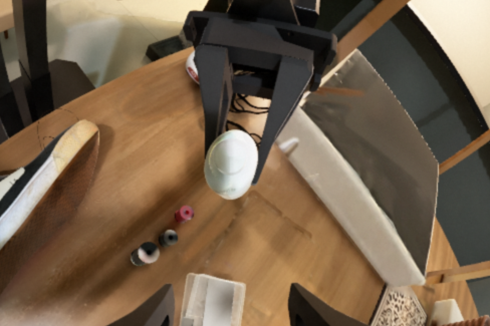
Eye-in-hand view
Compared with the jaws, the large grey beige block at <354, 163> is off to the right.
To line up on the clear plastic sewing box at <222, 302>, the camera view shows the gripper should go down.
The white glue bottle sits 13.1 cm from the camera.
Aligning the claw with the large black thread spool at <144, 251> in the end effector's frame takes 7.9 cm left and 5.7 cm down.
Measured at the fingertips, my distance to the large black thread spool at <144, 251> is 15.2 cm.
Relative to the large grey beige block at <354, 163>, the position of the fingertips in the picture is lower.
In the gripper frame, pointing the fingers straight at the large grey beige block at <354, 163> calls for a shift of 20.3 cm right and 1.8 cm down.
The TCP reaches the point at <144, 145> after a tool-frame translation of 11.0 cm left, 1.5 cm up and 25.3 cm forward.
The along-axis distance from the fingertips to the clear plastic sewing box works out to 14.2 cm.
